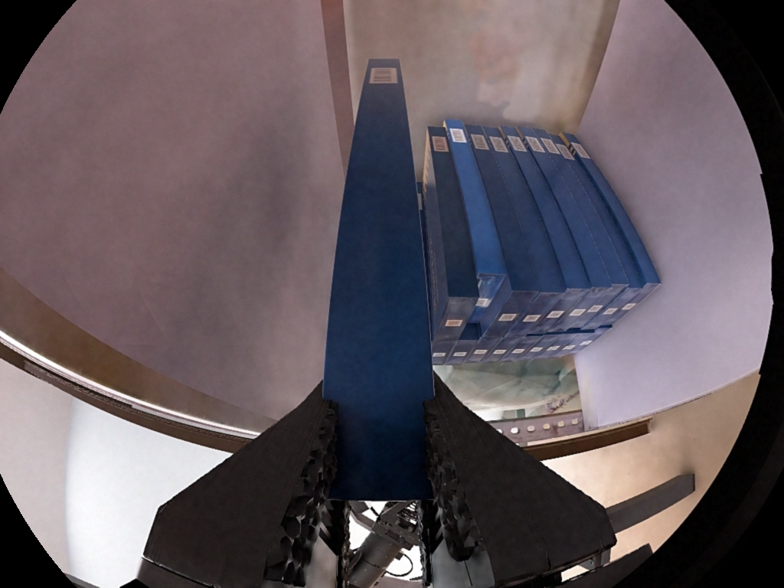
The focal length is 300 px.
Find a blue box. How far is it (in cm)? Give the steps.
Position in the image: (388, 311)
Opposite edges: (331, 280), (426, 280)
Size in the image = 426 - 331 = 95 px
Real size ≈ 2.6 cm
Distance = focal length × real size / size in the image = 300 × 2.6 / 95 = 8.2 cm
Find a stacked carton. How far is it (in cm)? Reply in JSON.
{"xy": [543, 162], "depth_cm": 31.3}
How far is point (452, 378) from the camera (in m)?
0.811
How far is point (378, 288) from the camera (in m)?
0.080
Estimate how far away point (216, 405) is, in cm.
8.7
